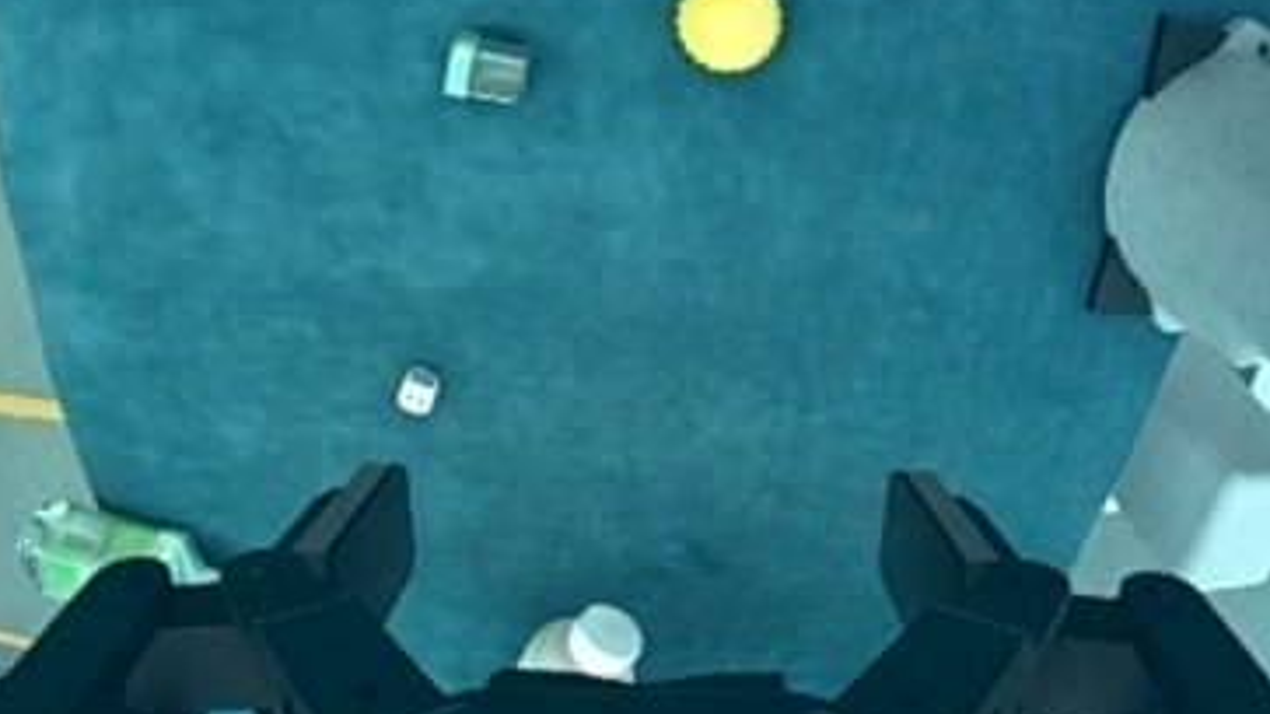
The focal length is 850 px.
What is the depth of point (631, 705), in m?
0.08
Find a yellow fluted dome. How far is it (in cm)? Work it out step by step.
Pixel: (729, 33)
Edges: (676, 19), (780, 19)
Span in the image = 780 - 676 = 104 px
True span ≈ 4.5 cm
Depth = focal length × true span / span in the image = 850 × 4.5 / 104 = 36.8 cm
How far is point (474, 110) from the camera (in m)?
0.38
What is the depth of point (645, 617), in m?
0.55
